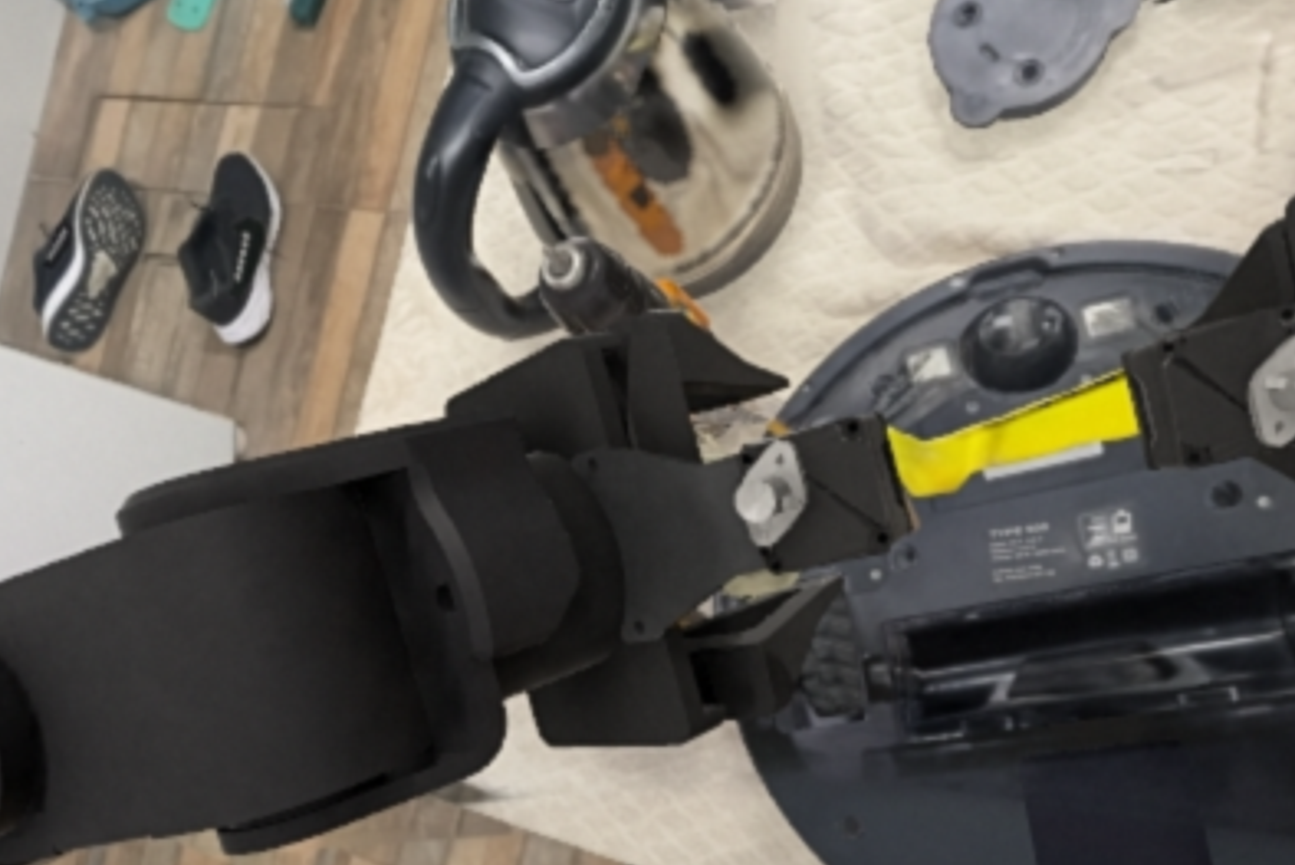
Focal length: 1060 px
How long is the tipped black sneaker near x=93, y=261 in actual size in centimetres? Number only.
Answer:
31
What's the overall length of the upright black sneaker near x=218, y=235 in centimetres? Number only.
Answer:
30
